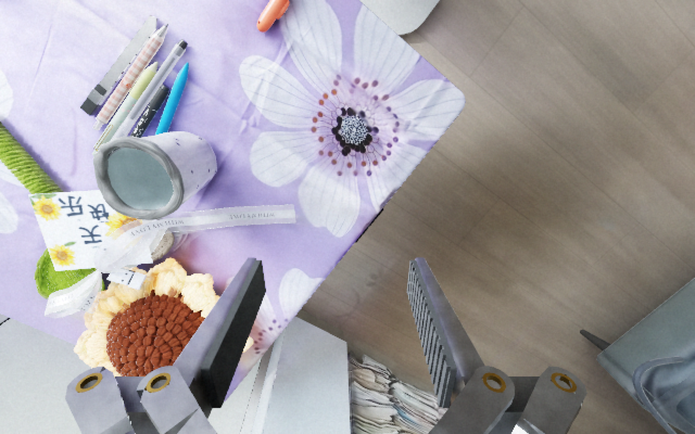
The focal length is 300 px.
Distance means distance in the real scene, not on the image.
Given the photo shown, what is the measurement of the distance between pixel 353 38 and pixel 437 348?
1.025 feet

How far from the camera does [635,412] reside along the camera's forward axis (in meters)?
1.323

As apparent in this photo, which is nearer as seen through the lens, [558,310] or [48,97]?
[48,97]

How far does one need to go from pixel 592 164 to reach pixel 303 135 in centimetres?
95.2

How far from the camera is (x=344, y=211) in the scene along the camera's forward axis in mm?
384

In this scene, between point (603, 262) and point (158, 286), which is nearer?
point (158, 286)

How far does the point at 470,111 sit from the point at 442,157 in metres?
0.143

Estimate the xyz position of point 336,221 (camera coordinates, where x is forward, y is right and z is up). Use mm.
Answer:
(389, -15, -6)

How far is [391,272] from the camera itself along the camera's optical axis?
1009 millimetres

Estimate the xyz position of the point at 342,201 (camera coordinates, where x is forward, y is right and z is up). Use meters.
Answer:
(0.379, -0.006, 0.020)

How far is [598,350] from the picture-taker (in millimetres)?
1175

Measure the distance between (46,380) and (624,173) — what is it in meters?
1.509

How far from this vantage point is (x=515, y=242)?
0.980 m

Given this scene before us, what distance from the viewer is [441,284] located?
1033 millimetres

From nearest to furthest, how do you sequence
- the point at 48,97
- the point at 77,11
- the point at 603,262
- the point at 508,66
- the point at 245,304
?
the point at 245,304 → the point at 77,11 → the point at 48,97 → the point at 508,66 → the point at 603,262

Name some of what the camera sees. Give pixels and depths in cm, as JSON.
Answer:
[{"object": "orange cylinder", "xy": [270, 15], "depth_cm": 29.1}, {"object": "pink checked pen", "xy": [143, 55], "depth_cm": 30.3}, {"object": "black marker pen", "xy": [141, 129], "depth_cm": 33.0}, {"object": "silver utility knife", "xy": [112, 76], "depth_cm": 31.3}, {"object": "blue pen", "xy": [177, 91], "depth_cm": 31.7}]

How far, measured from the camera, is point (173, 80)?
1.053 ft

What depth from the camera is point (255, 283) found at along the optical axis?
141 millimetres
